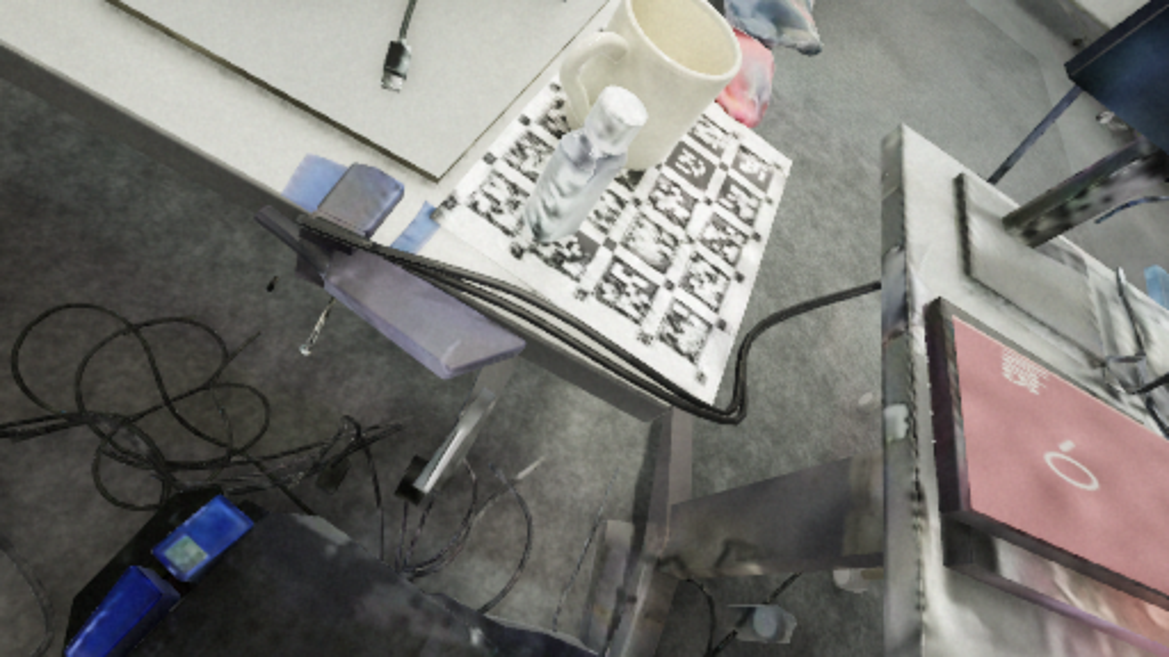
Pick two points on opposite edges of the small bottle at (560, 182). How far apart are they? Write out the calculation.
True size ≈ 3.7 cm
Opposite edges: (541, 171), (596, 202)
Size in pixels = √((596 − 541)² + (202 − 171)²) = 63 px
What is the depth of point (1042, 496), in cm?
38.4
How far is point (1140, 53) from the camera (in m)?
0.38
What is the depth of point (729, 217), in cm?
43.1
